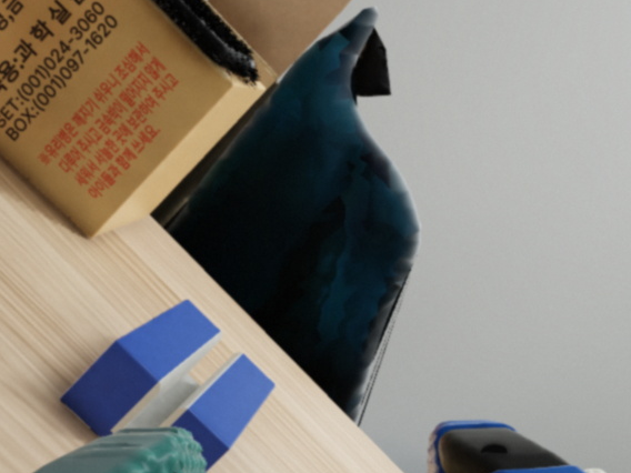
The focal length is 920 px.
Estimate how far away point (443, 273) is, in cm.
151.1
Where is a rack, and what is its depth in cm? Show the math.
Pixel: (162, 382)
Edge pixels: (115, 340), (227, 450)
Apparent size = sqrt((227 - 115)^2 + (450 - 340)^2) = 157 px
Physical size: about 5.1 cm
Depth = focal length * physical size / apparent size = 920 * 5.1 / 157 = 29.9 cm
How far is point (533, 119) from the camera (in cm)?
137.3
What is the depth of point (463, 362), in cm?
169.9
